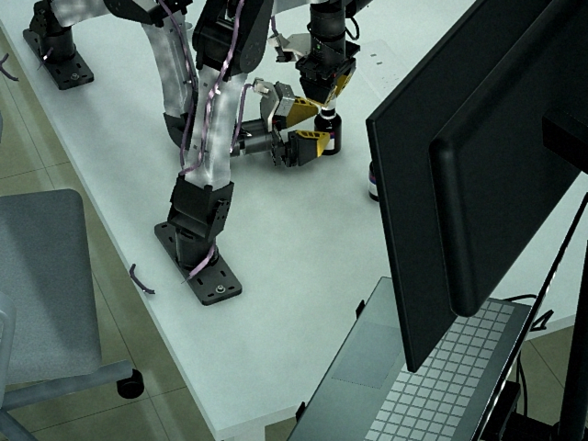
measured depth of the surface at column 166, row 336: 2.47 m
the surface at column 242, row 32 depth value: 2.37 m
distance from camera to the surface at column 38, row 215: 3.07 m
the surface at column 74, row 299 depth (from camera): 2.90 m
farther of the surface at column 408, row 412 and the surface at column 497, row 55: the surface at column 408, row 412
